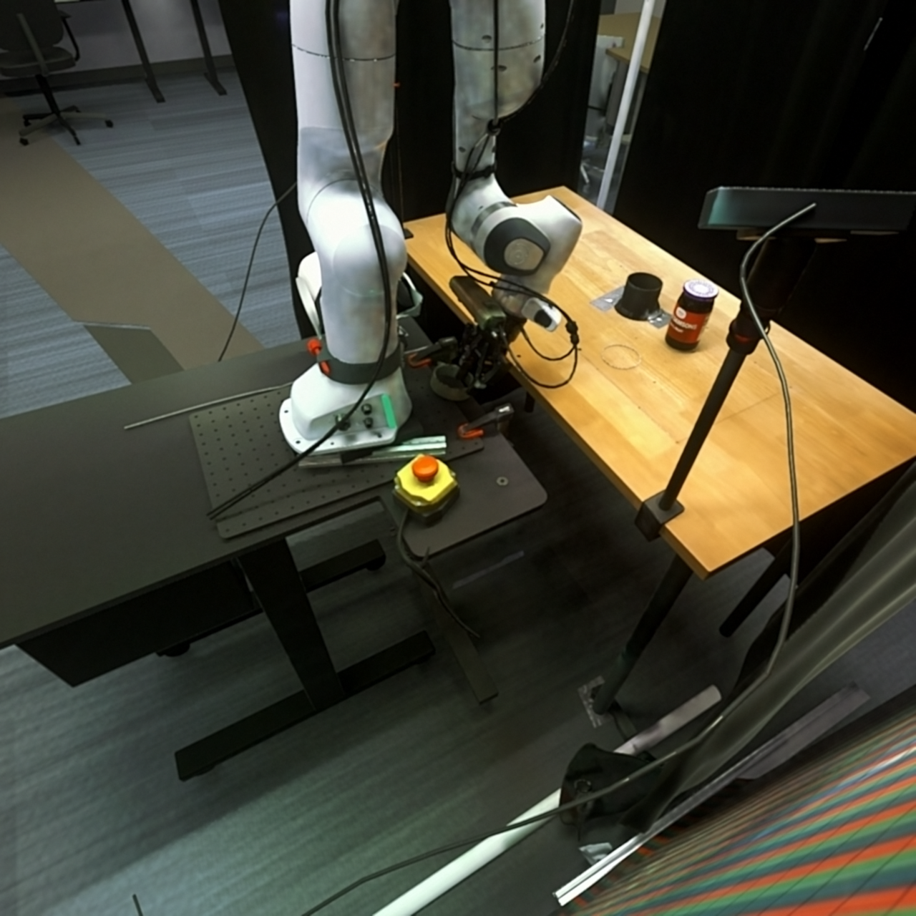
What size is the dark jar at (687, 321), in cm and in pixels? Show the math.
Actual size: about 11.3 cm
Edge pixels: (678, 350), (696, 299)
Size in the image = sqrt((696 - 678)^2 + (350 - 299)^2) = 54 px
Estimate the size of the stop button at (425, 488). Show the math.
Actual size: about 10.1 cm
Edge pixels: (401, 469), (450, 509)
Size in the image = sqrt((450 - 401)^2 + (509 - 469)^2) = 63 px
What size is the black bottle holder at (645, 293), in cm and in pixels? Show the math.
Actual size: about 11.3 cm
Edge pixels: (631, 319), (652, 274)
Size in the image = sqrt((652 - 631)^2 + (319 - 274)^2) = 50 px
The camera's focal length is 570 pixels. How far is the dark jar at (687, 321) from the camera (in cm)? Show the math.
Distance from the camera = focal length * actual size / size in the image = 570 * 11.3 / 54 = 119.3 cm
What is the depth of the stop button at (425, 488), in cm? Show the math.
Distance from the camera = focal length * actual size / size in the image = 570 * 10.1 / 63 = 91.4 cm
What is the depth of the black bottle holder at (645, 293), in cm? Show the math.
Distance from the camera = focal length * actual size / size in the image = 570 * 11.3 / 50 = 128.8 cm
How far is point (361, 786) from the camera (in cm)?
140.3
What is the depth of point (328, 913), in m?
1.240
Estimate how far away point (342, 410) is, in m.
0.900
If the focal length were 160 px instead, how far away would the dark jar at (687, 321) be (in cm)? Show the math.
Distance from the camera = focal length * actual size / size in the image = 160 * 11.3 / 54 = 33.5 cm
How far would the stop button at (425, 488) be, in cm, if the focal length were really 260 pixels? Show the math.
Distance from the camera = focal length * actual size / size in the image = 260 * 10.1 / 63 = 41.7 cm
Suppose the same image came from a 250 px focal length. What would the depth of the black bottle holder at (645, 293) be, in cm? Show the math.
Distance from the camera = focal length * actual size / size in the image = 250 * 11.3 / 50 = 56.5 cm
